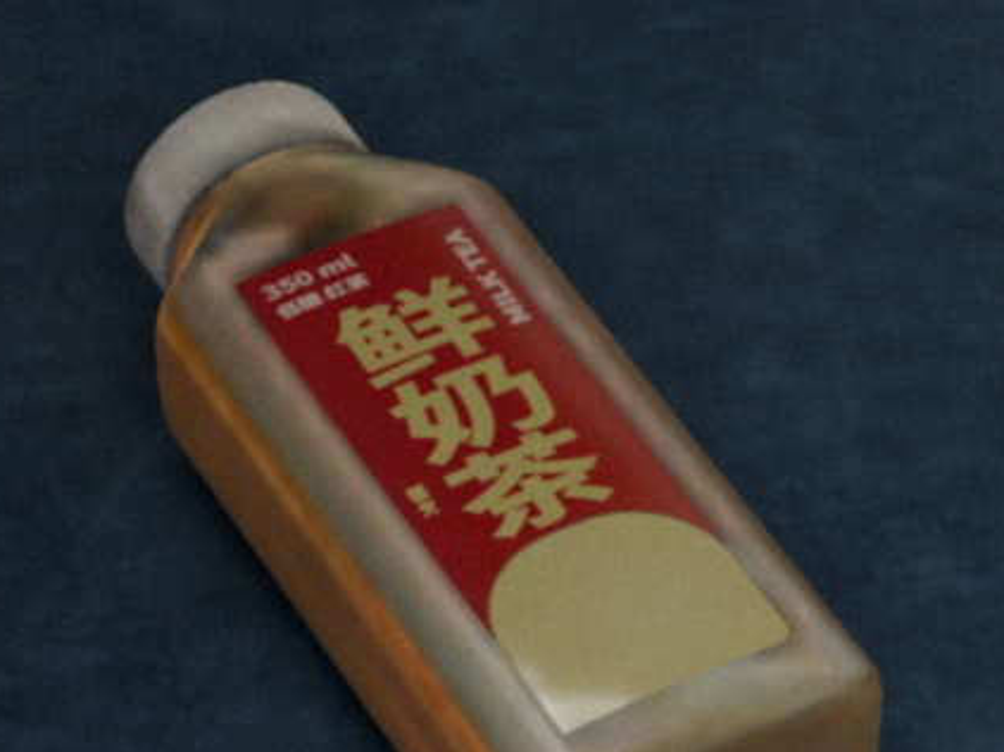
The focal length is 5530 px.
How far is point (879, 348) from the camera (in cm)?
92.9
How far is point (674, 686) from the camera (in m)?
0.82
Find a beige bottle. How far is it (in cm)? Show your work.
Pixel: (493, 505)
Opposite edges: (326, 652), (668, 409)
Size in pixels = √((668 - 326)² + (652 - 409)²) = 420 px
Real size ≈ 6.5 cm
Depth = focal length × real size / size in pixels = 5530 × 6.5 / 420 = 85.6 cm
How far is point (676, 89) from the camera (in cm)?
97.2
